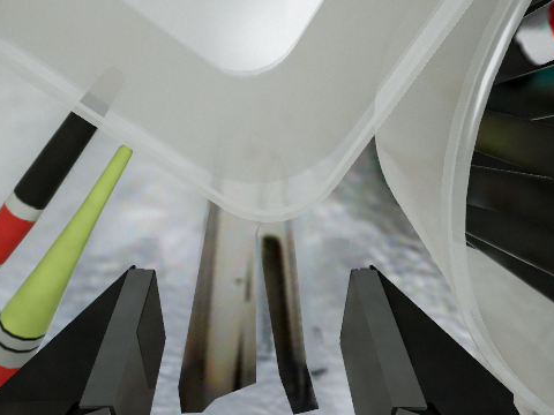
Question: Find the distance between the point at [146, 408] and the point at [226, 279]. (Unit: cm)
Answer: 3.8

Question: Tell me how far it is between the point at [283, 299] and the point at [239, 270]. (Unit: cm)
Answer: 1.6

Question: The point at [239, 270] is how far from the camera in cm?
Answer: 11.8

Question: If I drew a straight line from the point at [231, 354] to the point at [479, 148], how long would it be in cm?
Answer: 8.8

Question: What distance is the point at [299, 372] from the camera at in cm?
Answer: 13.2

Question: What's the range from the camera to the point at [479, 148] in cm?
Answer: 8.6

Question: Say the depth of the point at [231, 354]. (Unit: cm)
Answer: 12.8

